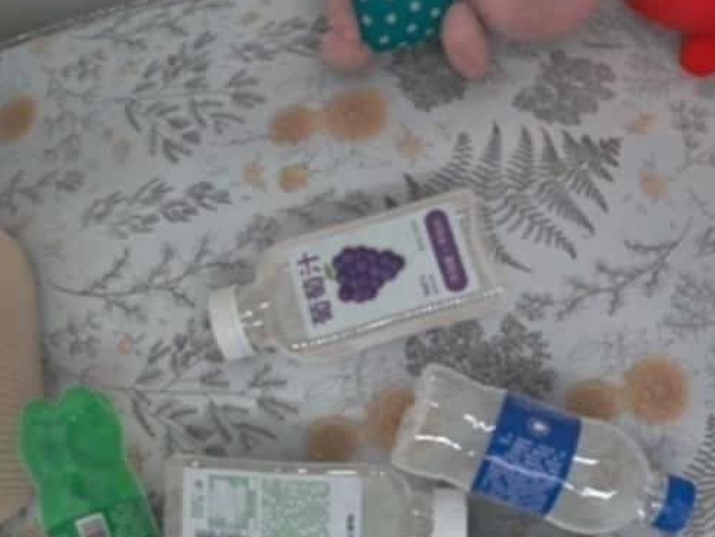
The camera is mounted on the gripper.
How far away from the viewer does the point at (583, 89) sit?
41.3 cm.

Give the 3D distance separating the green plastic bottle located at (74, 450) and the point at (16, 276).
12.8 cm.

Who is nearer to the camera, the green plastic bottle located at (74, 450) or the point at (585, 51)?
The green plastic bottle located at (74, 450).

